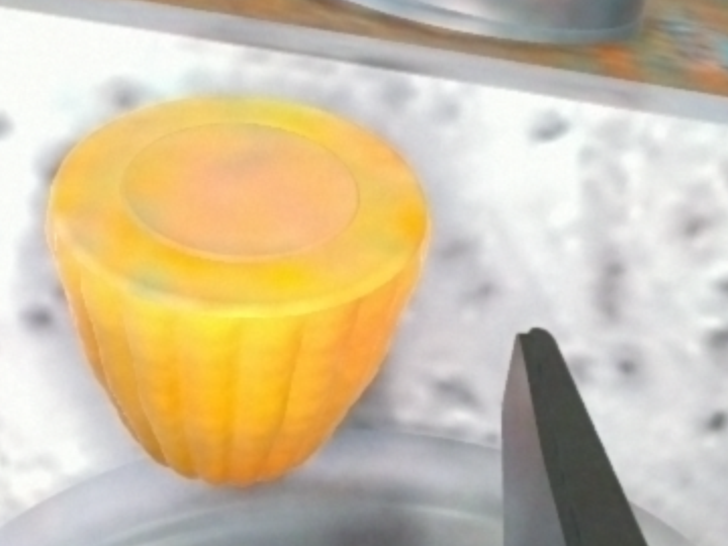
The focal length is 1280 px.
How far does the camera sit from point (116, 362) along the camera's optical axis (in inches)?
4.64

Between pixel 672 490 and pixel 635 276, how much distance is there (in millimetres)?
31

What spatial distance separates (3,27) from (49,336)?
0.123 ft

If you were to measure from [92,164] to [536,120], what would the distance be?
0.050 m

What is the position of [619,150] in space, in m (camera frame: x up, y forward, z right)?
(0.014, 0.144, 0.028)

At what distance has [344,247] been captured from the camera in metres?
0.116

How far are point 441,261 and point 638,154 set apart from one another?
2.5 centimetres

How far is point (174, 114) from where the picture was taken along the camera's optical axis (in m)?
0.131

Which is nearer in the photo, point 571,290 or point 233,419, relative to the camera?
point 233,419

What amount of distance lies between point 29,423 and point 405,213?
61mm

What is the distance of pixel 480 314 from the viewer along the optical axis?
0.497 feet

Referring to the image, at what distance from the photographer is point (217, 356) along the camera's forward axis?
0.111 m

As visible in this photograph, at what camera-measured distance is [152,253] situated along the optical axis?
113mm

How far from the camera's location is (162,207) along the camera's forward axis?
118 millimetres

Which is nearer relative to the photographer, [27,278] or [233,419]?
[233,419]

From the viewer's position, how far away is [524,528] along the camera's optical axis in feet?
0.364

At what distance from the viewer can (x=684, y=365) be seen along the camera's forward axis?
15.6 centimetres

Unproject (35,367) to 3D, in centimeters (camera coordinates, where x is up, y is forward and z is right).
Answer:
(-1.1, 15.1, -3.9)

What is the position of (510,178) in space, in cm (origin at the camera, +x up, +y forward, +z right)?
(1.1, 14.4, 1.6)

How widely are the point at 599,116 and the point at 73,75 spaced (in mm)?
58
